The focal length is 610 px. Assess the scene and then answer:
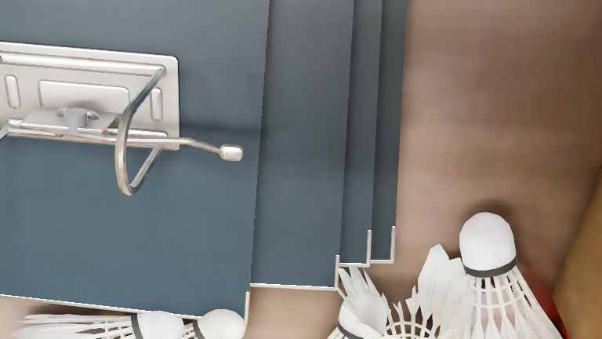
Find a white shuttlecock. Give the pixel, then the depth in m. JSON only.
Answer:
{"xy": [444, 300], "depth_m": 0.303}

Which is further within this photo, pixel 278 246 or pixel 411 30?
pixel 278 246

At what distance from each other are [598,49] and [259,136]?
14.6 centimetres

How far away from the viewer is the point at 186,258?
301 mm

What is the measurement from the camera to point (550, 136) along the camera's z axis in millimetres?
273

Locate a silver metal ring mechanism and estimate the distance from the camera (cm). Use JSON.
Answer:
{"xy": [108, 87], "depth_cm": 25.9}

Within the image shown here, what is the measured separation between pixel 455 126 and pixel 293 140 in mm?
73

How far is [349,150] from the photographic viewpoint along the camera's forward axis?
27.5 cm

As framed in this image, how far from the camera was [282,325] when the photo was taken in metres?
0.332

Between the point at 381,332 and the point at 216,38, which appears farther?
the point at 381,332

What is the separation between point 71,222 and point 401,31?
177 mm

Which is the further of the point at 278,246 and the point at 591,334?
the point at 278,246

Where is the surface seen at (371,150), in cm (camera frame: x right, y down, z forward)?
(3.2, -0.9, 27.4)

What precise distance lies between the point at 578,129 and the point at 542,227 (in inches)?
2.05

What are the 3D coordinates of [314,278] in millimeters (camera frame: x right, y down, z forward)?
(7, 54, 305)

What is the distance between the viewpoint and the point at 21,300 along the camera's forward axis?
1.046 feet

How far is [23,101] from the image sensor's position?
0.265 meters

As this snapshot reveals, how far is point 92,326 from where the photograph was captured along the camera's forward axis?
1.042ft

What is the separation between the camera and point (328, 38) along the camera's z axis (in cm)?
24.9
